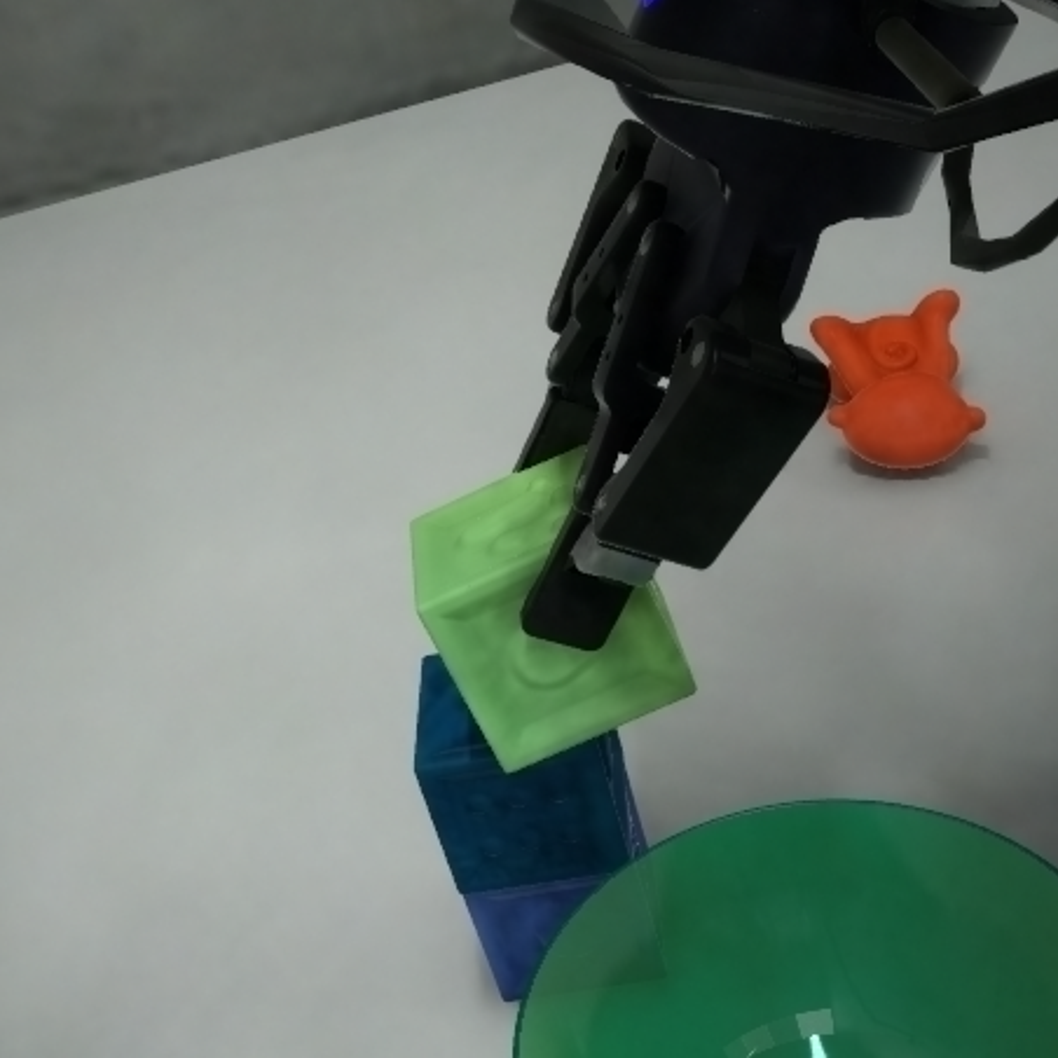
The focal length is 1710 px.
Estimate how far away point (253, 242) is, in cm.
115.3
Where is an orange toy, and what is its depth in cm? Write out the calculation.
Pixel: (890, 403)
Edges: (836, 399), (957, 372)
Size in pixels = √((957 - 836)² + (399 - 372)²) = 124 px
Actual size ≈ 5.3 cm
Depth = focal length · actual size / size in pixels = 1710 · 5.3 / 124 = 73.1 cm
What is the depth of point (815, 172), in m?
0.35
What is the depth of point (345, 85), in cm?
128.4
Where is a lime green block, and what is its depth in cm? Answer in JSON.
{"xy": [635, 677], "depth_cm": 43.0}
